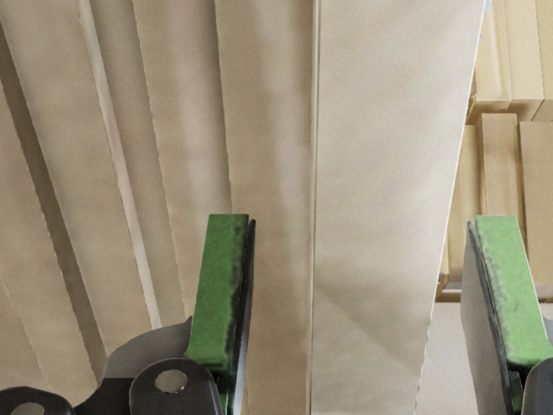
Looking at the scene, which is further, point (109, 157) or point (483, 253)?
point (109, 157)

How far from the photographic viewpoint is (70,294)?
0.880 feet

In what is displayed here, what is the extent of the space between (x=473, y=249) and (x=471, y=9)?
0.069m

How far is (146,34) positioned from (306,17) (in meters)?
0.036

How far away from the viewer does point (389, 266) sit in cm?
12.4

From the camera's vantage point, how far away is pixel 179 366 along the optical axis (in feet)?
0.432

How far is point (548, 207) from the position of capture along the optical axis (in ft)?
5.727

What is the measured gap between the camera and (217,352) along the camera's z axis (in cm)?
13.7

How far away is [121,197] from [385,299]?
135 mm

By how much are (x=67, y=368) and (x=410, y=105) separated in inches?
8.55

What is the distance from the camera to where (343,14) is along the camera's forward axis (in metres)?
0.097

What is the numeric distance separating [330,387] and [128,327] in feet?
0.548

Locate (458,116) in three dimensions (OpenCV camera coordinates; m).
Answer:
(0.021, -0.010, 0.106)

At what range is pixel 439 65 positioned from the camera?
10.1cm

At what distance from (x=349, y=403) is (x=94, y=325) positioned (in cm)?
16.7

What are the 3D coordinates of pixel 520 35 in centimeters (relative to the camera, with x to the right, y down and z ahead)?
(50.2, -35.4, 191.4)

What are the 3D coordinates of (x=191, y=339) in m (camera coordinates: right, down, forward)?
(-0.013, 0.020, 0.139)

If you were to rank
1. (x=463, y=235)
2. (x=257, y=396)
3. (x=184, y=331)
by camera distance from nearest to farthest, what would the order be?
(x=184, y=331) → (x=257, y=396) → (x=463, y=235)

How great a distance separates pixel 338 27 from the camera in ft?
0.321

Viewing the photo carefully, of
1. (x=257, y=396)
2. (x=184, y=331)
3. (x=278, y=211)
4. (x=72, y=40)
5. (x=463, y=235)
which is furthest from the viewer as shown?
(x=463, y=235)

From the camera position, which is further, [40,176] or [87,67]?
[40,176]

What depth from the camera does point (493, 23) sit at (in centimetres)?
189.9

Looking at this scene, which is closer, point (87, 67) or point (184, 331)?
point (184, 331)
